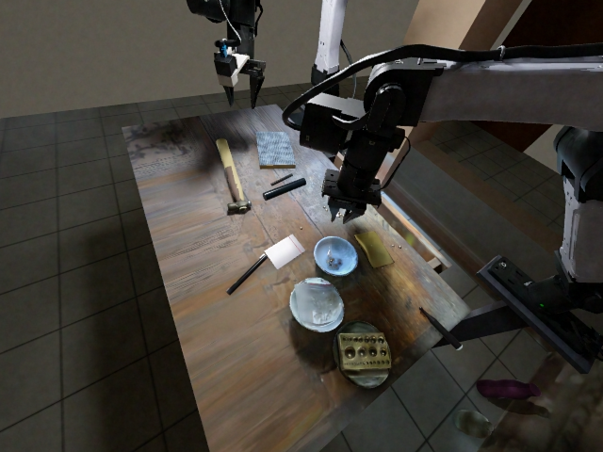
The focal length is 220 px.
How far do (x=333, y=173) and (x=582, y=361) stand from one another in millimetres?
580

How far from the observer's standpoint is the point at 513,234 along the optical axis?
1.127 metres

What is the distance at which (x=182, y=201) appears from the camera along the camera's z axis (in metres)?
0.514

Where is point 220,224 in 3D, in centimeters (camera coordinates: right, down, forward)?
(-17.9, -0.3, 49.0)

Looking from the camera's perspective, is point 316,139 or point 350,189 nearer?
point 316,139

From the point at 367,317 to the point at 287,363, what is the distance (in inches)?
6.48

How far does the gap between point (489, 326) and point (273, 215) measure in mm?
597

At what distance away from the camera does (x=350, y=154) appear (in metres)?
0.320

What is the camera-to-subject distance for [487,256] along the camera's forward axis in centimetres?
127.3

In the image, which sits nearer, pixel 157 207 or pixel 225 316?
pixel 225 316

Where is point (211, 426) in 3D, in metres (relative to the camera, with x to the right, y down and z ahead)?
(-0.122, 0.272, 0.300)

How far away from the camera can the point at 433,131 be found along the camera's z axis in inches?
57.49

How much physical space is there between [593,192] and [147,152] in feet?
2.722

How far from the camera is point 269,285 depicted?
424 millimetres

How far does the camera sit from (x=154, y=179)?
542 mm

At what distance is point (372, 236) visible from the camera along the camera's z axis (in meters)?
0.521

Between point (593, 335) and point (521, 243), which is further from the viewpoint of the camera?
point (521, 243)
